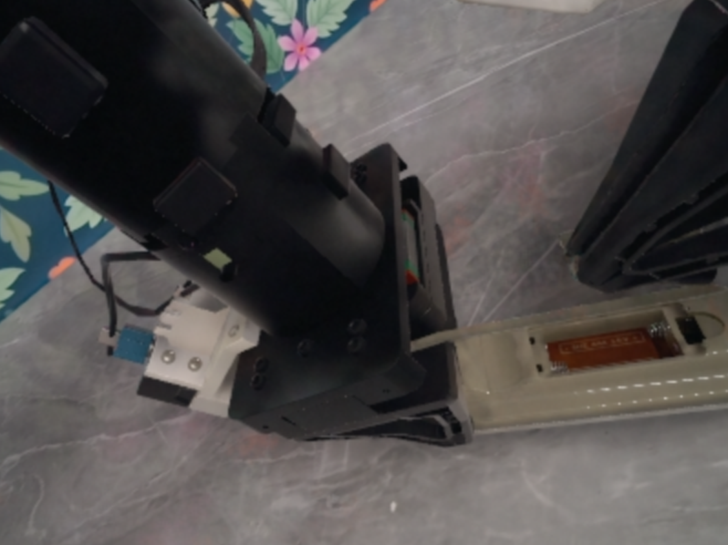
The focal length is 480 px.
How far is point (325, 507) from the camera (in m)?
0.218
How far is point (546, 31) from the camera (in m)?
0.395
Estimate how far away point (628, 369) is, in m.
0.180
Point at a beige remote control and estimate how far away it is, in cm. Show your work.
Location: (509, 372)
Endpoints: (591, 304), (604, 420)
Size in pixels = sqrt((604 - 591)**2 + (420 - 304)**2) = 117 px
Physical size ~ 4.9 cm
Depth = focal length * physical size / size in pixels = 480 * 4.9 / 117 = 20.1 cm
